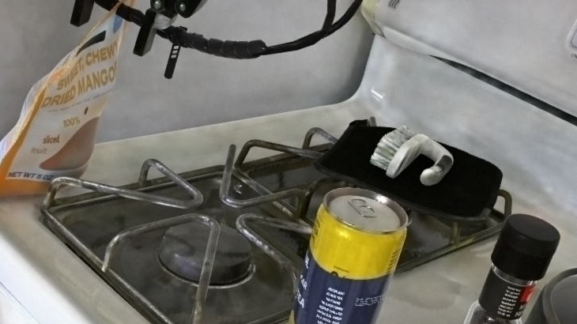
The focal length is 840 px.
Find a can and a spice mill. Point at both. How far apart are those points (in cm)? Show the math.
Can: pixel (363, 256), depth ~ 50.0 cm
Spice mill: pixel (503, 313), depth ~ 63.1 cm
Gap across the image ~ 12.5 cm
Depth gap = 63.1 - 50.0 = 13.1 cm
Distance = sqrt(gap across the image**2 + depth gap**2) = sqrt(12.5**2 + 13.1**2) = 18.1 cm
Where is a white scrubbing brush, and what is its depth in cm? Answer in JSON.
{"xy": [384, 156], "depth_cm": 80.5}
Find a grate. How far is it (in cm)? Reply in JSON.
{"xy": [307, 152], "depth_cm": 85.0}
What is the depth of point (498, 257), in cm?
61.7
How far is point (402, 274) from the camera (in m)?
0.756
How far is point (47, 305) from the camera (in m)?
0.617
